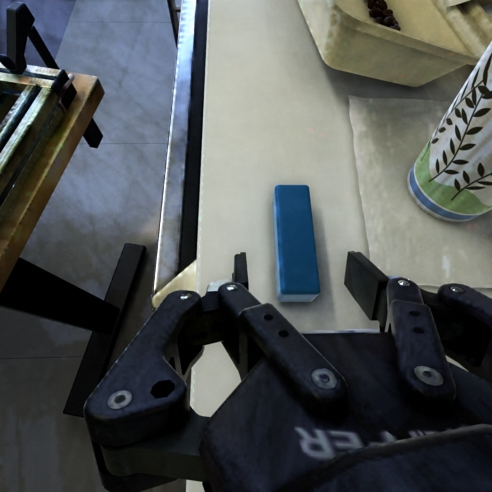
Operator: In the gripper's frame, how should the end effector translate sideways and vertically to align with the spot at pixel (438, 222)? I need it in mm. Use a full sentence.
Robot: The alignment correction needed for the spot at pixel (438, 222) in the gripper's frame is 116 mm right and 11 mm up.
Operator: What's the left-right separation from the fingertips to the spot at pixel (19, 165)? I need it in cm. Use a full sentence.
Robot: The left/right displacement of the spot at pixel (19, 165) relative to the tool tip is 31.7 cm left.
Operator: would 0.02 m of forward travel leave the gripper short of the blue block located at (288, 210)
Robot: yes
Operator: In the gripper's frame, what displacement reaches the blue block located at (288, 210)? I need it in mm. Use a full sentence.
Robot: The TCP reaches the blue block located at (288, 210) after a tool-frame translation of 1 mm right, 26 mm up and 32 mm forward.
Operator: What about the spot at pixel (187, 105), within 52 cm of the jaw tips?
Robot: yes
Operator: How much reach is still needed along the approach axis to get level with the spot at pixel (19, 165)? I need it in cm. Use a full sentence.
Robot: In the gripper's forward direction, the gap from the tips to the spot at pixel (19, 165) measures 24.5 cm.
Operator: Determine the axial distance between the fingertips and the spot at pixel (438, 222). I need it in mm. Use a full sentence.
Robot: Depth-wise, along the approach, the spot at pixel (438, 222) lies in front of the fingers by 48 mm.
